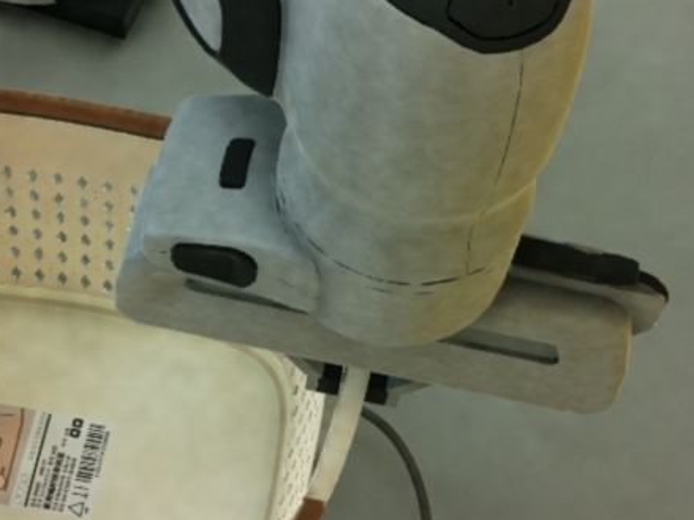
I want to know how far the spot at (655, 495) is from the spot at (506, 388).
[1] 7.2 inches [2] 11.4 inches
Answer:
[2] 11.4 inches
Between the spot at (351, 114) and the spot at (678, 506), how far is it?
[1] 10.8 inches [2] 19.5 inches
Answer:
[2] 19.5 inches
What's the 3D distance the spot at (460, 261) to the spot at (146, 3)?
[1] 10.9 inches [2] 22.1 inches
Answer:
[2] 22.1 inches
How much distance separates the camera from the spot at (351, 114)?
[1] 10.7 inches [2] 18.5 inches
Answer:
[2] 18.5 inches
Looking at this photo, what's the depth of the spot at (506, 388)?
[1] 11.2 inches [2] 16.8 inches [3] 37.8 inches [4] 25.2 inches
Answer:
[4] 25.2 inches
